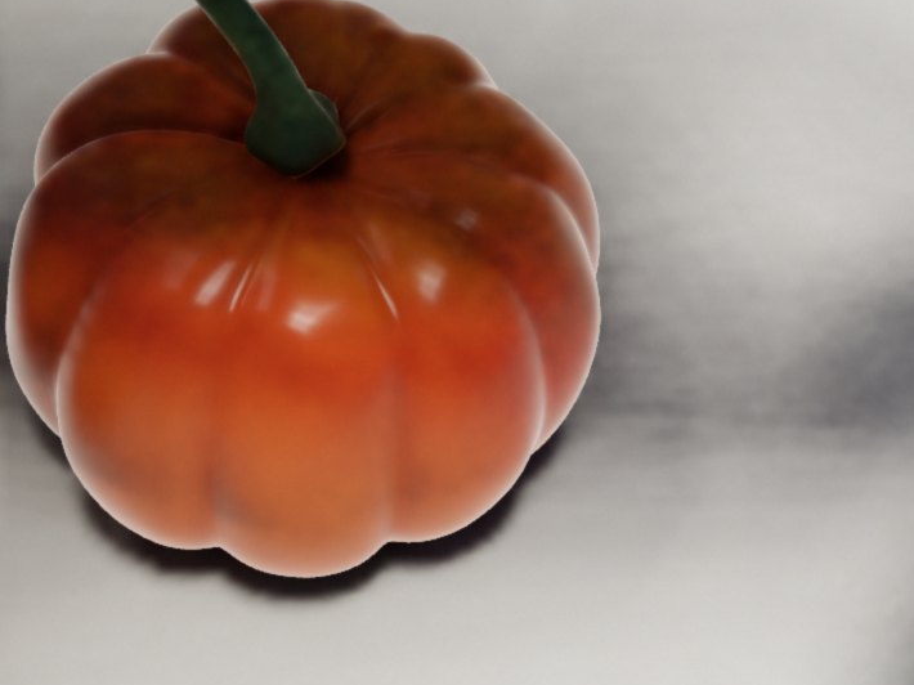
**Question:** Could you tell me the width of the orange pumpkin at (267,388)? Tell me briefly.
**Answer:** 8.0 cm or so.

